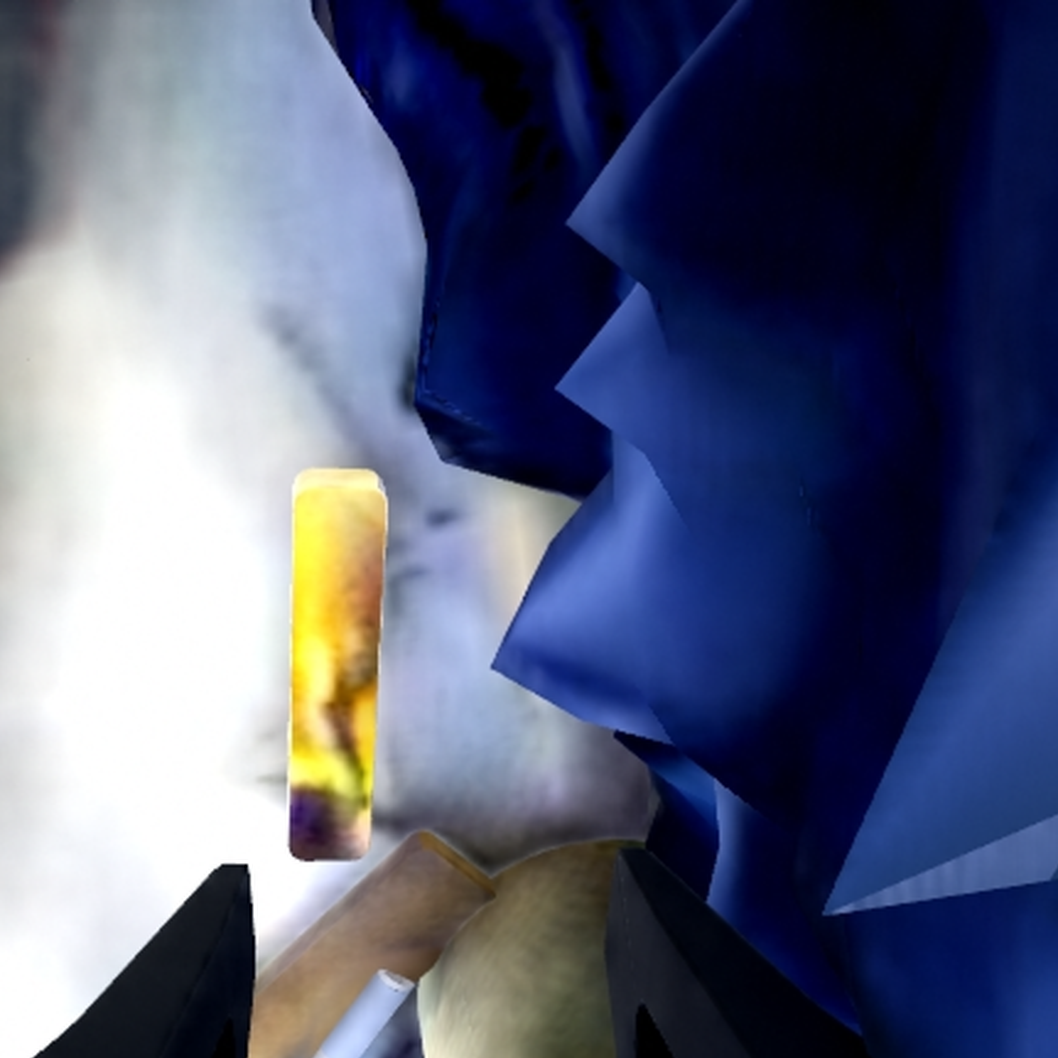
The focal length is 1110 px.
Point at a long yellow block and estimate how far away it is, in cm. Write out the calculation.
Pixel: (344, 686)
Endpoints: (289, 664), (379, 666)
Apparent span = √((379 - 289)² + (666 - 664)²) = 90 px
True span ≈ 1.8 cm
Depth = focal length · true span / apparent span = 1110 · 1.8 / 90 = 22.2 cm
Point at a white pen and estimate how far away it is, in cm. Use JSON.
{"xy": [371, 1002], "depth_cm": 26.2}
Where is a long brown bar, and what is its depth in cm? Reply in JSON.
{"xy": [418, 931], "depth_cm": 25.8}
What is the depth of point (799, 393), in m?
0.094
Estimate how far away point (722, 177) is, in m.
0.083
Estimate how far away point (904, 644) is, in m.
0.083
